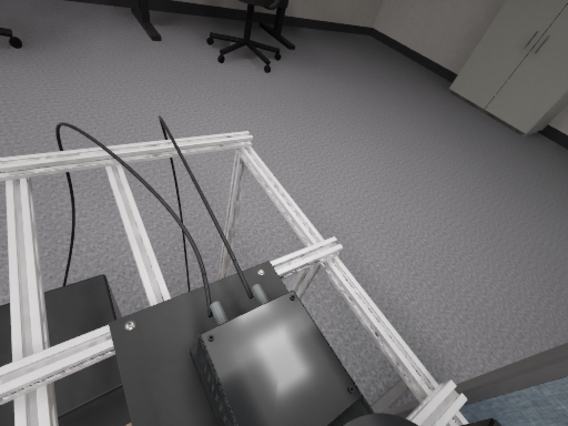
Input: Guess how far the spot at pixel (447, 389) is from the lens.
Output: That's 274 mm.
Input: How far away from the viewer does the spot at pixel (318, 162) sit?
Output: Approximately 1585 mm.
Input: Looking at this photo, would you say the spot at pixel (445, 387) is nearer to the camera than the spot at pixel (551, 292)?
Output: yep
